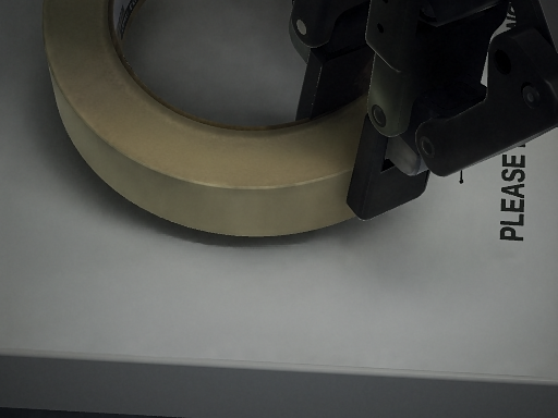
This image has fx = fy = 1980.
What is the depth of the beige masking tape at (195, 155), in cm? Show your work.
Physical span: about 8.6 cm
Opposite edges: (49, 67), (348, 186)
Span in the image = sqrt((348 - 49)^2 + (186 - 67)^2) = 322 px
Depth = focal length * physical span / span in the image = 1980 * 8.6 / 322 = 52.9 cm
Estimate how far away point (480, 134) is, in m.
0.442
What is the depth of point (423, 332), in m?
0.515
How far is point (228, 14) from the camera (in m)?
0.572
